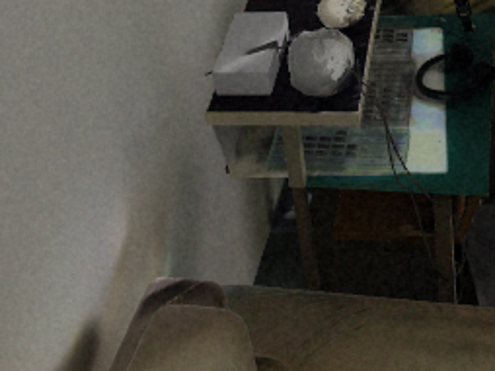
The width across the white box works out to 0.14 metres.
